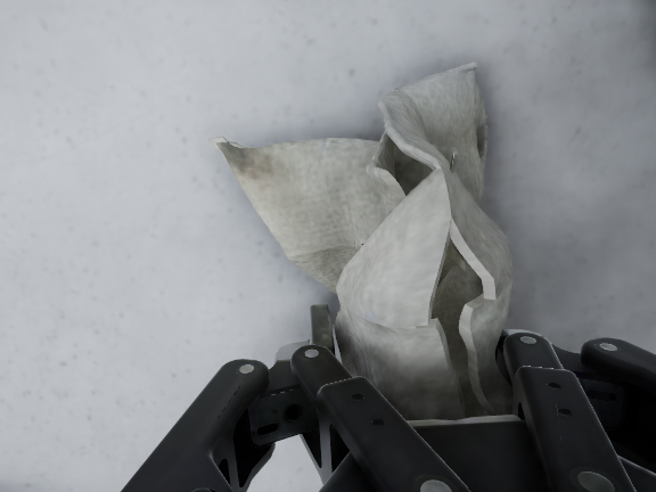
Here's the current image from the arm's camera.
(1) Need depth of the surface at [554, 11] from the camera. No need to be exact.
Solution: 15 centimeters
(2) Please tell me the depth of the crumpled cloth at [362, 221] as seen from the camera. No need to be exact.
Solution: 13 centimeters
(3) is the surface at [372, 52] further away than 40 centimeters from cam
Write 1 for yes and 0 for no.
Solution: 0
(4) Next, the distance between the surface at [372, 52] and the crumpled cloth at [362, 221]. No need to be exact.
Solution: 6 centimeters
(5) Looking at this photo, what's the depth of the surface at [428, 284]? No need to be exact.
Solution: 10 centimeters
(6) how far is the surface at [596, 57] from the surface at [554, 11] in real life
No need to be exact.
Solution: 2 centimeters
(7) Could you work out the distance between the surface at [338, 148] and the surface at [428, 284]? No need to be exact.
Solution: 5 centimeters
